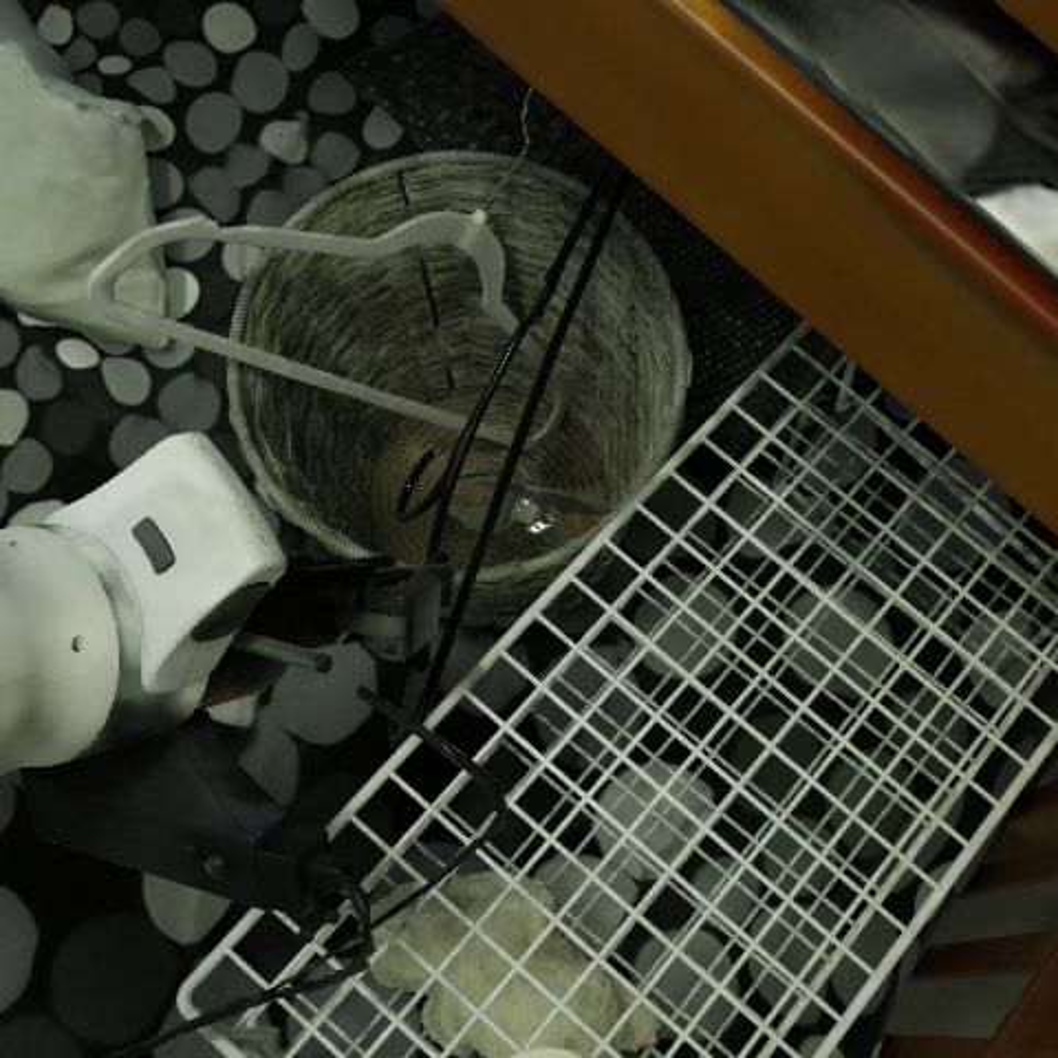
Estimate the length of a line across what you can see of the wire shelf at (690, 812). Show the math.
Actual size ≈ 25.1 cm
Endpoints: (495, 645), (883, 978)
Size in the image = √((883 - 495)² + (978 - 645)²) = 511 px
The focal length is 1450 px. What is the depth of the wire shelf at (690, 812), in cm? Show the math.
Distance from the camera = focal length · actual size / size in the image = 1450 · 25.1 / 511 = 71.2 cm
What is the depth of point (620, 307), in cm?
96.5
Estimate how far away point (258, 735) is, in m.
1.028
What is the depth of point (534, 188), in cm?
92.5
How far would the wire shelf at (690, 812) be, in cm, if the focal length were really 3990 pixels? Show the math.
Distance from the camera = focal length · actual size / size in the image = 3990 · 25.1 / 511 = 196.0 cm
